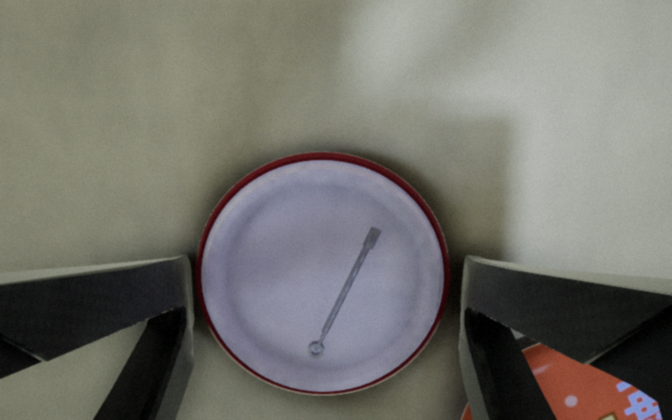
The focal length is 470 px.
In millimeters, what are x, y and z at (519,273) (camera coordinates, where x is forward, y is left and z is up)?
(66, -26, -9)

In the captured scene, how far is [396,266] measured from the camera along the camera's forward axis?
0.093 metres

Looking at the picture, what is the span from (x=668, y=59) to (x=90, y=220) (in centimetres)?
11.8

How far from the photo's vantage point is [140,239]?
98 millimetres

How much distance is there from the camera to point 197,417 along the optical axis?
0.348 feet

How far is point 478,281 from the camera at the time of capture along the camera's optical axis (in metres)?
0.084

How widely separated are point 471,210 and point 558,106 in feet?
0.086

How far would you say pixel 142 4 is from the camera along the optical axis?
3.50 inches

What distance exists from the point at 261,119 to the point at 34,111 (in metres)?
0.044

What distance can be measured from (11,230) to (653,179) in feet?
0.430

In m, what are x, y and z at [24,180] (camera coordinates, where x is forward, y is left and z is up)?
(0.096, 0.063, 0.006)

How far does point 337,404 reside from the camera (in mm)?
105

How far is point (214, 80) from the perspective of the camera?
9.2cm

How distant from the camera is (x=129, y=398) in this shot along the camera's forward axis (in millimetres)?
78

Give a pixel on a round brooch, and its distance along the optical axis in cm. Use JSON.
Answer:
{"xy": [309, 264], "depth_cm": 9.3}
